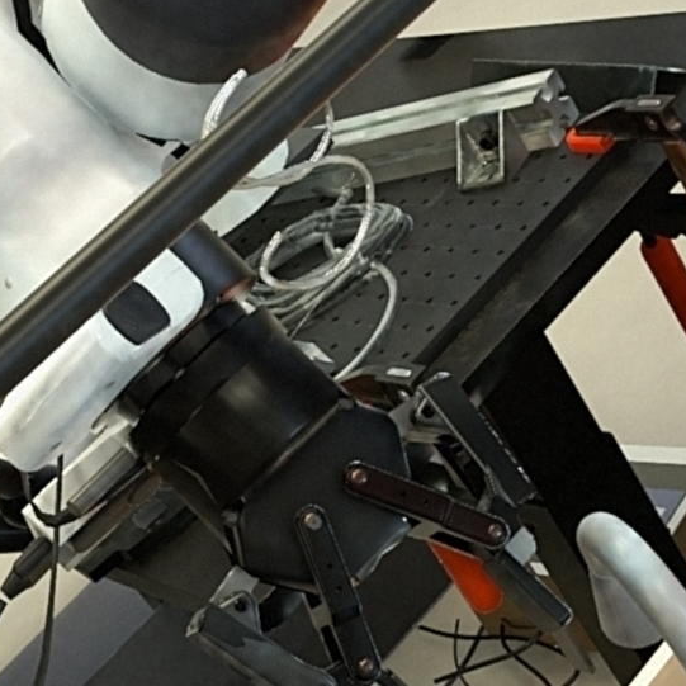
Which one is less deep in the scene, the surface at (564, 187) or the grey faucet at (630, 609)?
The grey faucet at (630, 609).
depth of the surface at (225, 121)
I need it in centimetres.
53.4 cm.
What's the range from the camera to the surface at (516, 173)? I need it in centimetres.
123.6 cm.
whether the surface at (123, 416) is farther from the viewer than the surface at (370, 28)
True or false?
True.
